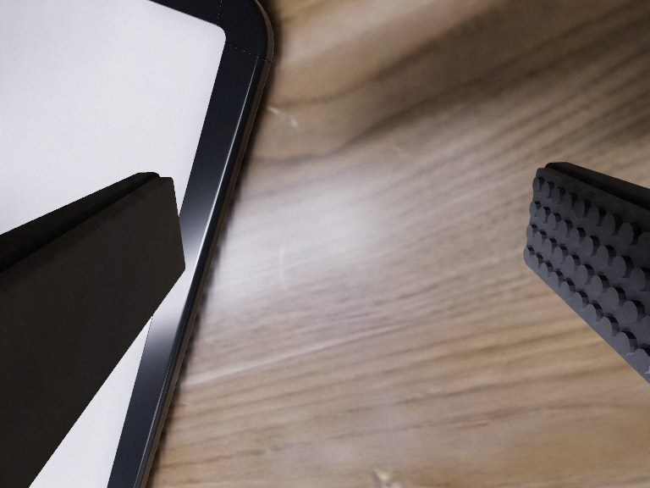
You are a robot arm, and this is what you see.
[request] How far should you strafe to line up with the spot at column 531, row 427?
[reply] Right: 7.5 cm
[request] From the fingertips, how far forward (along the gripper axis) is the spot at column 531, row 427?
[reply] 4.3 cm
[request] What movement along the gripper's own three axes takes its tips to the spot at column 135, row 434?
[reply] Left: 8.9 cm, down: 12.1 cm and forward: 5.9 cm
[request] Current distance from fingertips to the spot at column 138, row 140?
[reply] 10.9 cm
[request] How much should the hand move up or down, in its own frame, to line up with the spot at column 531, row 427?
[reply] Down: 10.2 cm
